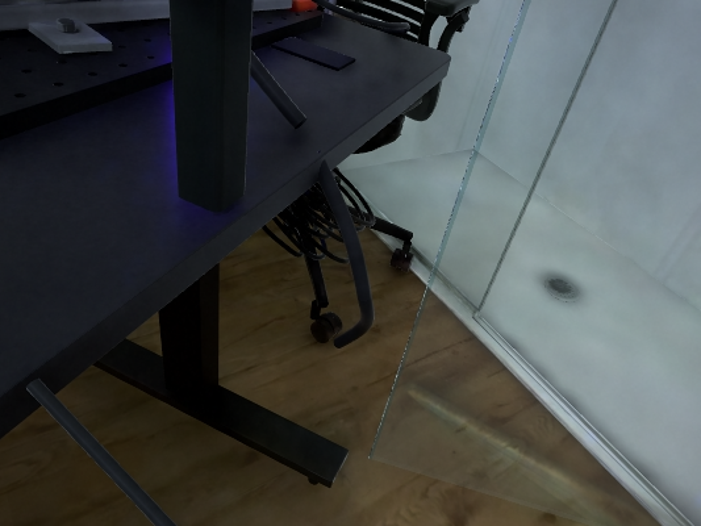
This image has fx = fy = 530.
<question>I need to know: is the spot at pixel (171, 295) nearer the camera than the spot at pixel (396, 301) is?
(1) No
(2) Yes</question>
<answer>(2)</answer>
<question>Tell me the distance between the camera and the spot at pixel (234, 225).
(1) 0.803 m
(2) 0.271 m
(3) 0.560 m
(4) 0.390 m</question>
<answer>(2)</answer>
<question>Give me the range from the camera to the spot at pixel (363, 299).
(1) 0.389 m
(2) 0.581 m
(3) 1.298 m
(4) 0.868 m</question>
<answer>(1)</answer>
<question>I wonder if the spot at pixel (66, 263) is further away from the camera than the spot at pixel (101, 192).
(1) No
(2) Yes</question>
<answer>(1)</answer>
